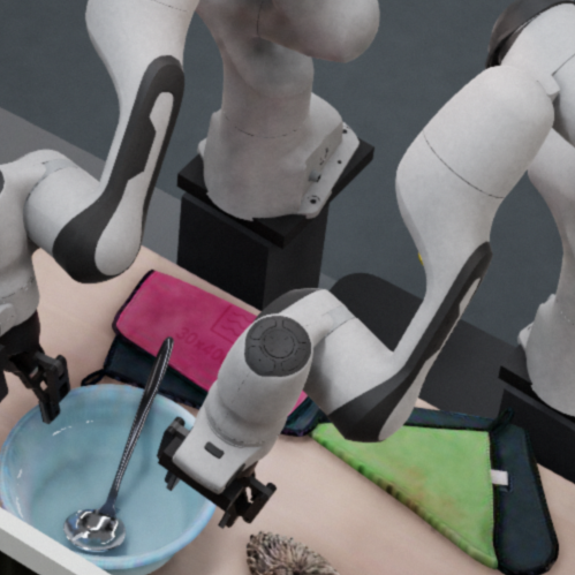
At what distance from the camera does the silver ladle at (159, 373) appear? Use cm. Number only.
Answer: 330
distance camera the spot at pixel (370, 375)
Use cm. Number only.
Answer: 294
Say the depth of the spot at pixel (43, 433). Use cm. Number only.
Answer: 329
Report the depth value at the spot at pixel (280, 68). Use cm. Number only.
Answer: 344
